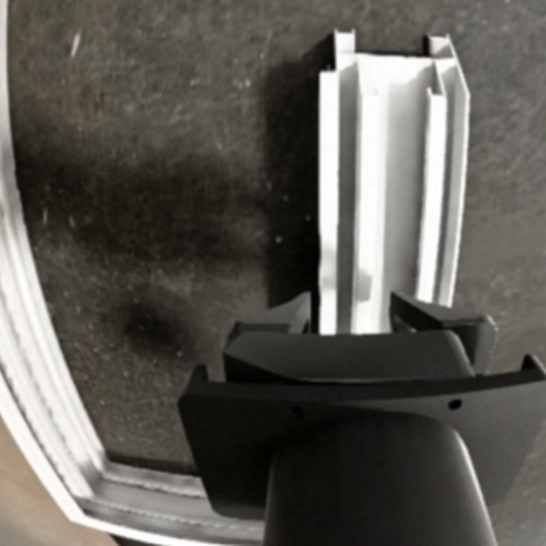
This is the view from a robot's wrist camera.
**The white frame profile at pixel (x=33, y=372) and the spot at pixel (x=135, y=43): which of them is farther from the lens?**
The more distant is the white frame profile at pixel (x=33, y=372).

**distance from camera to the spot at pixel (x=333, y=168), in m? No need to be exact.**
About 0.19 metres.

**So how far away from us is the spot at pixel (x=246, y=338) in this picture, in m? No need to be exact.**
I'd estimate 0.12 metres.

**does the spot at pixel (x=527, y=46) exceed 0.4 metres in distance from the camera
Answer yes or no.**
No.

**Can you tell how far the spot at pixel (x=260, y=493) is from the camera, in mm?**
Around 117 millimetres.

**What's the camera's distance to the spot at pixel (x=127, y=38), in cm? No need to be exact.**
Roughly 20 centimetres from the viewpoint.

